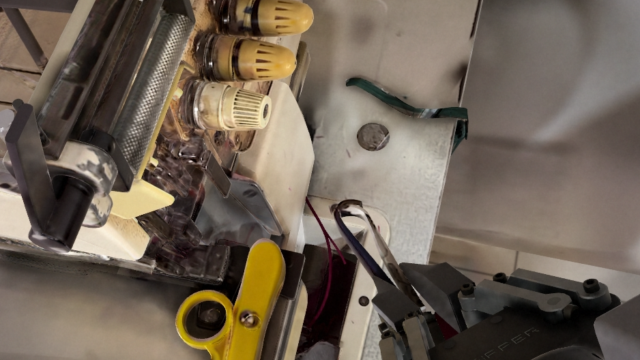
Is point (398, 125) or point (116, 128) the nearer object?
point (116, 128)

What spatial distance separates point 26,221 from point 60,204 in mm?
141

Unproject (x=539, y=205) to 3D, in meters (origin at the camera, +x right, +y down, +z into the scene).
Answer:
(0.314, 0.037, 1.084)

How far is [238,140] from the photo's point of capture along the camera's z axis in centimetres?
40.8

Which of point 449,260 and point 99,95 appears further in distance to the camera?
point 449,260

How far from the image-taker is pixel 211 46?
1.135 feet

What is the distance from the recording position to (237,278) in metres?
0.376

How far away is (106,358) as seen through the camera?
0.362m

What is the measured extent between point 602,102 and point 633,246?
1.142 ft

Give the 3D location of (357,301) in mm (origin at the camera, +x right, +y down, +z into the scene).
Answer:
(22, 73, 455)

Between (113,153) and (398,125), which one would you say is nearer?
(113,153)

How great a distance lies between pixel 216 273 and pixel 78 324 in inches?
2.83

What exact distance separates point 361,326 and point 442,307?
0.131m

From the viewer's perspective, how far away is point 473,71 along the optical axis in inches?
34.19

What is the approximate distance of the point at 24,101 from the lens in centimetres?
31.6

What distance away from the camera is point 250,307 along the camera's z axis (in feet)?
1.156

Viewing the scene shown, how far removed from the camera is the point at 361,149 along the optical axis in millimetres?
512
